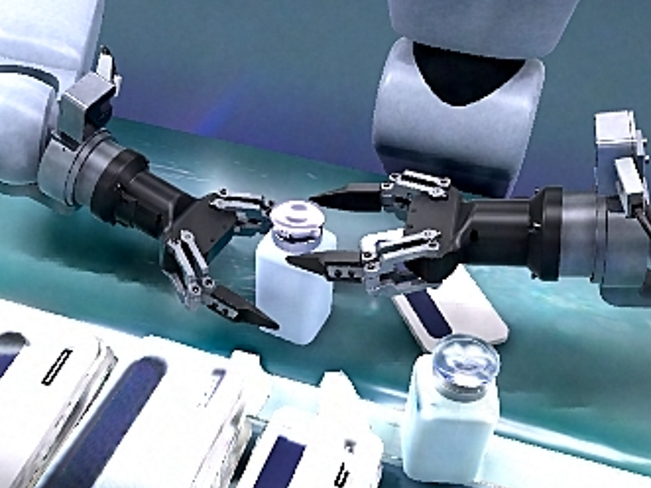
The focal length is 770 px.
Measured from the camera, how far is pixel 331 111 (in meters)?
2.41

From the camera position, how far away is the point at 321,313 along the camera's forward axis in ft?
2.13

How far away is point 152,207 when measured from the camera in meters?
0.64

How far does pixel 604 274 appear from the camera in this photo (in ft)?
1.74

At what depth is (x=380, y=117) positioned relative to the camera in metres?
0.86

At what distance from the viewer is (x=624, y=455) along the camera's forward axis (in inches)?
23.08

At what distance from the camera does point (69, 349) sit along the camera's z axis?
51.5 centimetres

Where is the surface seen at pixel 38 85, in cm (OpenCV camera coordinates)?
(-24.7, -13.4, 66.2)

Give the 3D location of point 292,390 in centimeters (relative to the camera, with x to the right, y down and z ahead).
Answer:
(-2.7, 11.7, 60.4)

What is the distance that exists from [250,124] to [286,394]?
1803mm

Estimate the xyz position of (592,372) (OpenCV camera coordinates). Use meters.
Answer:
(0.223, 0.109, 0.648)

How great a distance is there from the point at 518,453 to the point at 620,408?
0.11 m

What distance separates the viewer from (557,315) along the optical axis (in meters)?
0.70

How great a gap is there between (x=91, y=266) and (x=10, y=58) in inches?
7.93

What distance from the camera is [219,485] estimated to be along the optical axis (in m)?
0.51
